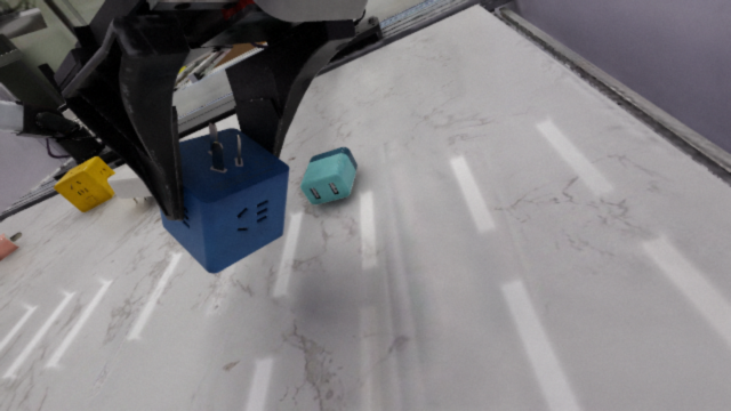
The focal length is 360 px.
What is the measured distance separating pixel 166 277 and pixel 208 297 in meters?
0.08

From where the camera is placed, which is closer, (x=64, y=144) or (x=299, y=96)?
(x=299, y=96)

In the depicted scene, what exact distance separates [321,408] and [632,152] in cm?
23.3

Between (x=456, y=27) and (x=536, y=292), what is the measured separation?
0.47 metres

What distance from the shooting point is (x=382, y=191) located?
0.989 ft

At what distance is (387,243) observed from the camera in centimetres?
25.2

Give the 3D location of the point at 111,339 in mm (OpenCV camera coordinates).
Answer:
(-212, 112, 303)

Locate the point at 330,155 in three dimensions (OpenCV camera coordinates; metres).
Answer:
(-0.031, -0.045, 0.327)

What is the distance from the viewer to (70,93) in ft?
0.55

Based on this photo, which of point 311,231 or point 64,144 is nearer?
point 311,231

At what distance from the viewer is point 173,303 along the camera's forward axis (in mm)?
305

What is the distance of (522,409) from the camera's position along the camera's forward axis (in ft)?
0.48

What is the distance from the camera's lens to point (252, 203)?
214 millimetres

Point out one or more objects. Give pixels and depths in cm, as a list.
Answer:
- blue cube socket [233,171]: 21.1 cm
- pink plug [9,244]: 60.3 cm
- teal usb charger plug [323,182]: 30.5 cm
- yellow cube socket [90,185]: 58.9 cm

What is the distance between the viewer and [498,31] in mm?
456

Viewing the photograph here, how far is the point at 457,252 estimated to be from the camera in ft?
0.72

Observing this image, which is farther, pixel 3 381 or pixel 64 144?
pixel 64 144

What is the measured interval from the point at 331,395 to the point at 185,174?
0.14m
